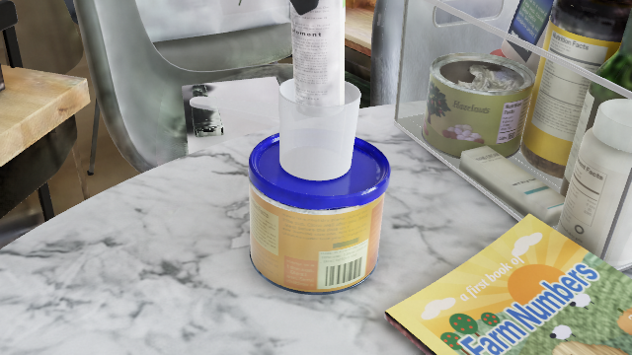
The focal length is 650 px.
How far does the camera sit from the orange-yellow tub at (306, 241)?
37.4 cm
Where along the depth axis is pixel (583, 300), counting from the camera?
37.7 cm
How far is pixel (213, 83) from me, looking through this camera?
134.0 cm
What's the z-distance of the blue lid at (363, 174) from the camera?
39.1 cm
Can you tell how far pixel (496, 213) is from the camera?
47.9 cm
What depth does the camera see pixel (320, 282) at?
39.0 cm
